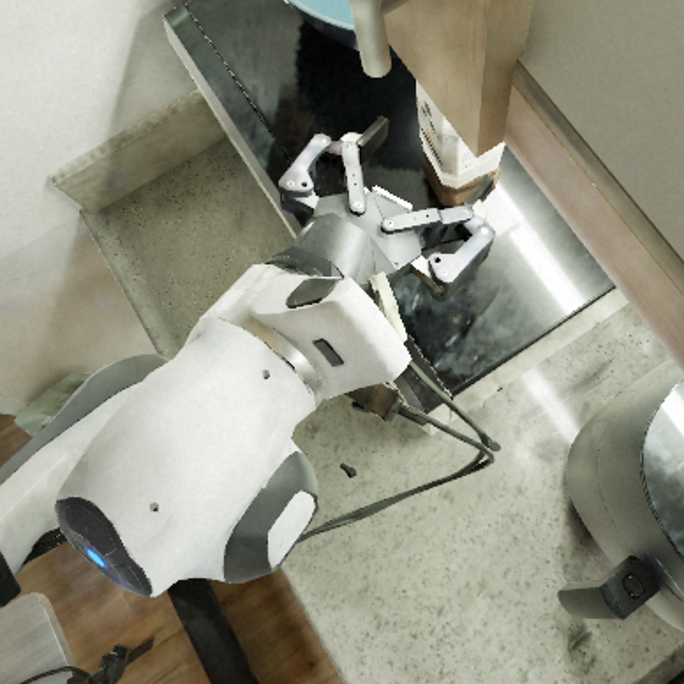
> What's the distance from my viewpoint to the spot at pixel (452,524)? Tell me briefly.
Maybe 859 millimeters.
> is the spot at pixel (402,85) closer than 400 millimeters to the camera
No.
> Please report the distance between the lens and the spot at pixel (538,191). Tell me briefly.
Depth: 629 millimeters.
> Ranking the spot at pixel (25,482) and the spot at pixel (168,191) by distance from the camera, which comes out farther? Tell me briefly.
The spot at pixel (168,191) is deeper.
